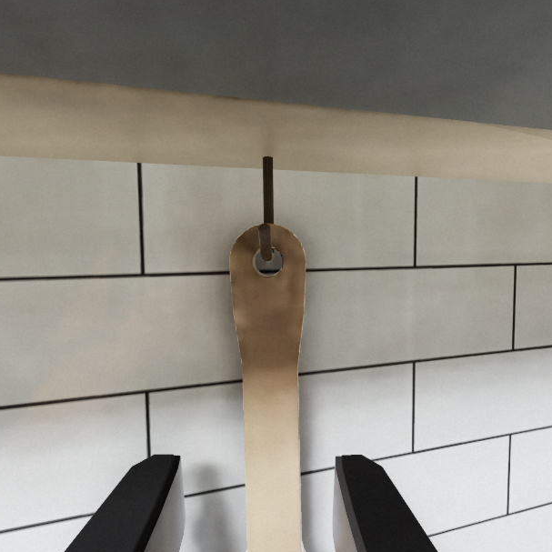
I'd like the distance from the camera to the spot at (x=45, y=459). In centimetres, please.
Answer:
10.3 cm
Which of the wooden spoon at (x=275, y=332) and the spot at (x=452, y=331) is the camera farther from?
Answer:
The spot at (x=452, y=331)
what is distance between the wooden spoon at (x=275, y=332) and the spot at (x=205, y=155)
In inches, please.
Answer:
2.1 in
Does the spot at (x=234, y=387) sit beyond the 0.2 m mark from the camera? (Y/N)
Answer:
N
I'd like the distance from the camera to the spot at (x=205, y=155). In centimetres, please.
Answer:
9.7 cm
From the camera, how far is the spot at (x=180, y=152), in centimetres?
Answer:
9.3 cm
